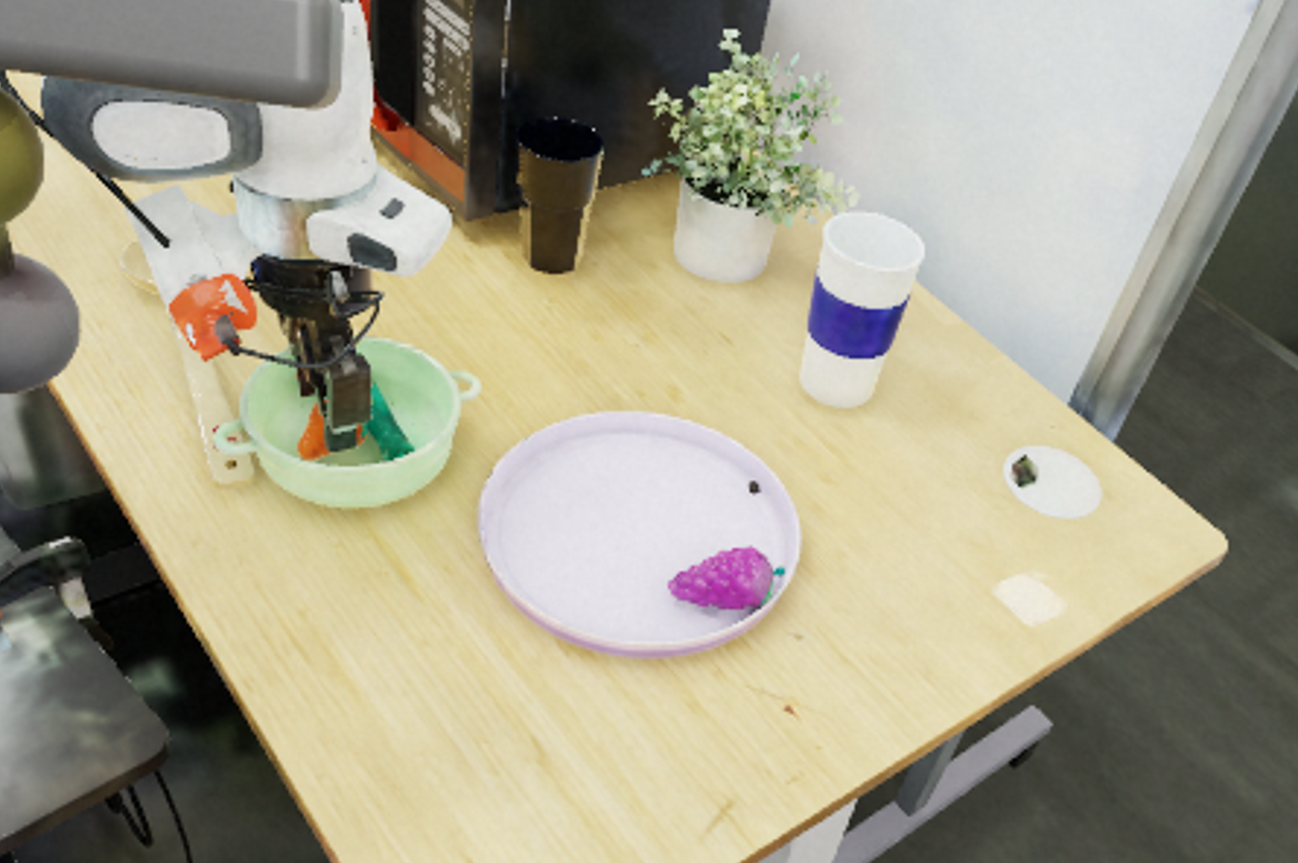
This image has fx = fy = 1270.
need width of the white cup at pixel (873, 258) About 8cm
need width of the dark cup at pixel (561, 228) About 7cm
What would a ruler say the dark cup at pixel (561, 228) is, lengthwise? About 14cm
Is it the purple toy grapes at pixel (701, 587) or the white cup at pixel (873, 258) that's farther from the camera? The white cup
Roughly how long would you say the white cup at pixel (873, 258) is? About 17cm
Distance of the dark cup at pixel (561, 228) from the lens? About 117cm
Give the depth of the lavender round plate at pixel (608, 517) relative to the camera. About 100cm
